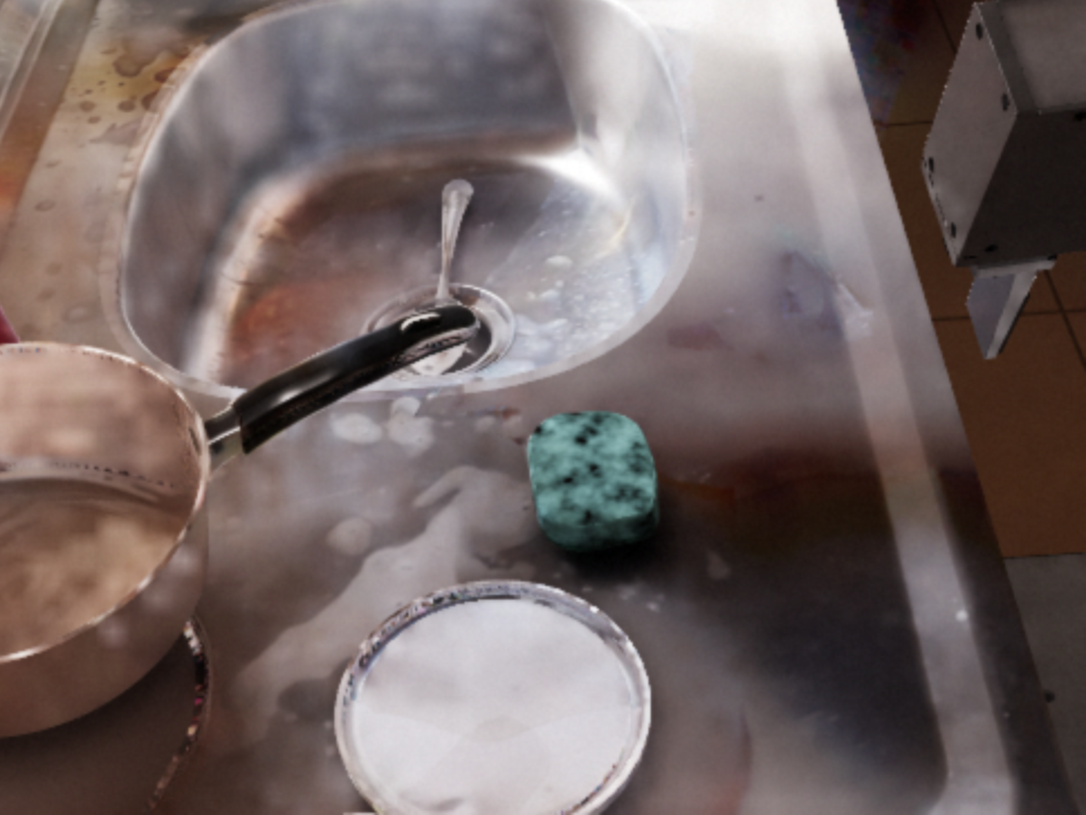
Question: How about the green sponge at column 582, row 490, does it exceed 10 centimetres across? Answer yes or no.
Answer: no

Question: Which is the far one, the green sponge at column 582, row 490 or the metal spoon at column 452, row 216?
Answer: the metal spoon

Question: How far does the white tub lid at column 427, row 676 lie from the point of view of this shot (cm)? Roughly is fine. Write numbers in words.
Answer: sixty-five centimetres

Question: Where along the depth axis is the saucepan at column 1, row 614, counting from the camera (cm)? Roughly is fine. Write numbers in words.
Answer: seventy-one centimetres

